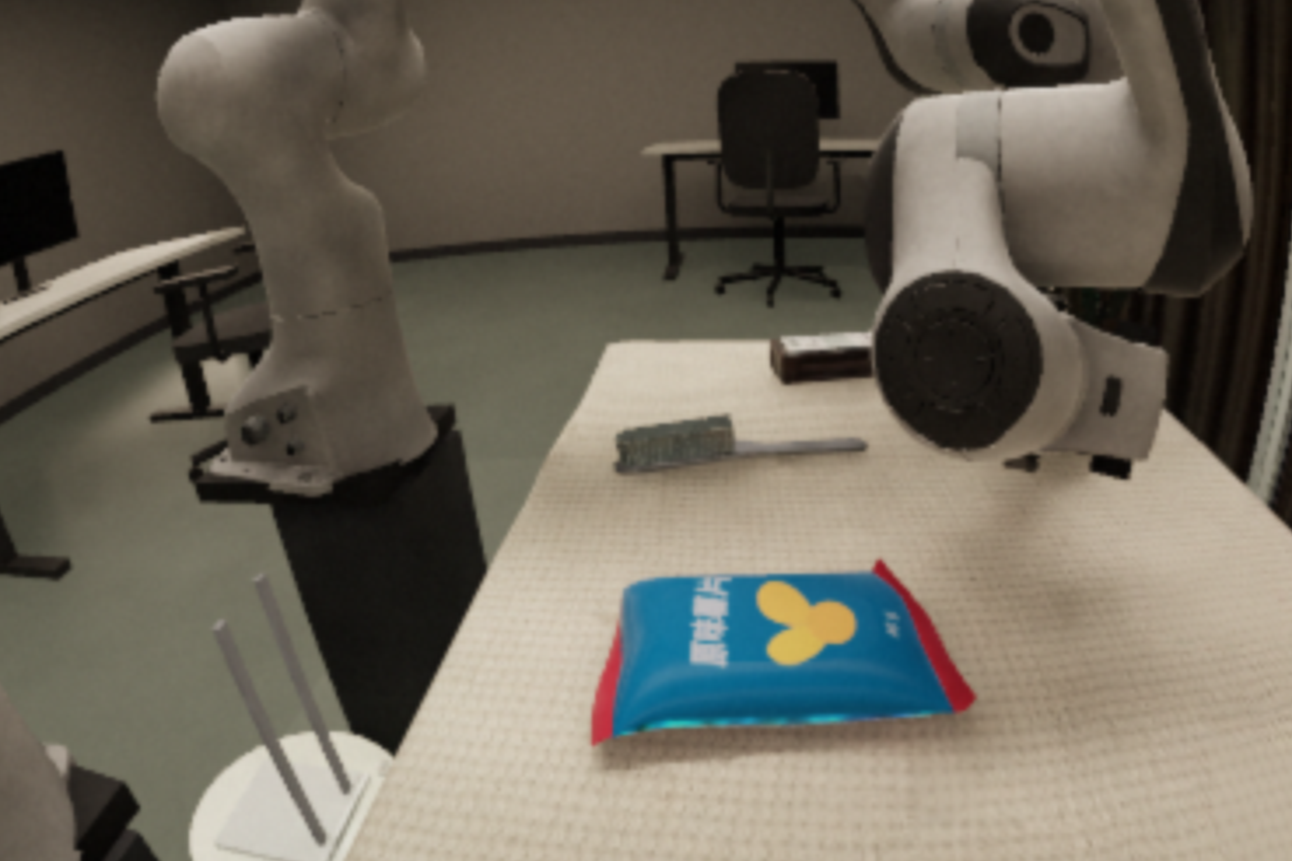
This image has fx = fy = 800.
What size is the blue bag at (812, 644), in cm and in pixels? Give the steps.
Actual span ≈ 17.6 cm
Endpoints: (605, 662), (938, 634)
Apparent span = √((938 - 605)² + (662 - 634)²) = 334 px
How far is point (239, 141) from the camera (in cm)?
47.5
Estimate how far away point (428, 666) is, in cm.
71.9
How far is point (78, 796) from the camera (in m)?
0.310
